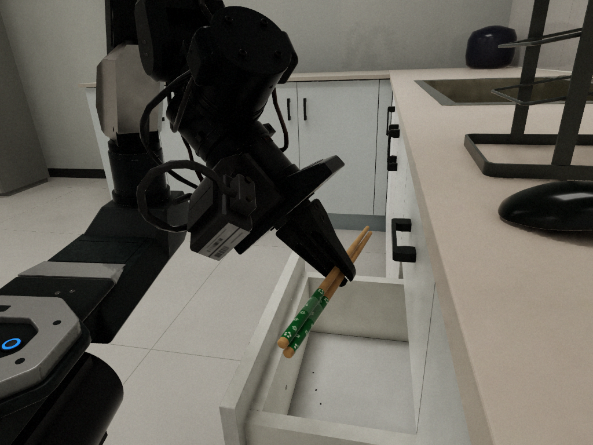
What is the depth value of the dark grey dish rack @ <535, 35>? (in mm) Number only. 308
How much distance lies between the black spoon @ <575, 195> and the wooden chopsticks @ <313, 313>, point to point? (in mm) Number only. 167
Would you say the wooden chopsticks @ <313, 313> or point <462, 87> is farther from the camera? point <462, 87>
